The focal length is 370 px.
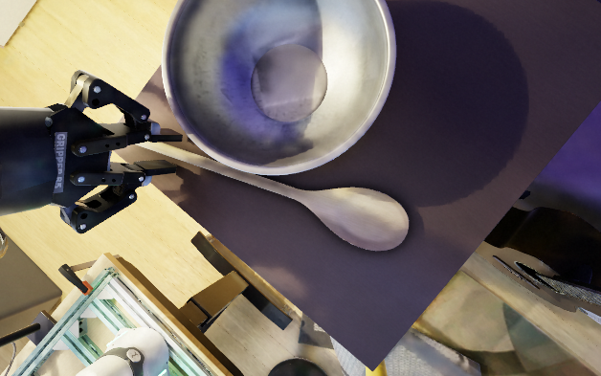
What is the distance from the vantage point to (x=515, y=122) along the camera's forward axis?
348 millimetres

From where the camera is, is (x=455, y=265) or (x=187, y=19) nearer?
(x=187, y=19)

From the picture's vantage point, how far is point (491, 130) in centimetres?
35.1

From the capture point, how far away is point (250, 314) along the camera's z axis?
1.89 meters

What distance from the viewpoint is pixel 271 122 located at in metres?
0.38

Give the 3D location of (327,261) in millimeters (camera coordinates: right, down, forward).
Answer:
(27, 73, 369)

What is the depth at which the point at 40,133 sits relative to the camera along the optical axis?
25.2 cm

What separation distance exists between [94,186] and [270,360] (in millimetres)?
1784

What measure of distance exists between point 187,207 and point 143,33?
196.3cm

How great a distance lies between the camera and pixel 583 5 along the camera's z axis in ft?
1.12

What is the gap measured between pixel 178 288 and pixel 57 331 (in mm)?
882

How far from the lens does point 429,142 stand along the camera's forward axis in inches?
14.09

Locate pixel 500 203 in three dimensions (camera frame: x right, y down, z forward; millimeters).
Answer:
(189, 14, 348)

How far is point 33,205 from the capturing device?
262 millimetres

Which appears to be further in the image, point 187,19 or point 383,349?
point 383,349

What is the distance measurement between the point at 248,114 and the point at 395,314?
0.24 metres

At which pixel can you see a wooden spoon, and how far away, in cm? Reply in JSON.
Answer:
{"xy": [340, 210], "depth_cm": 36.0}
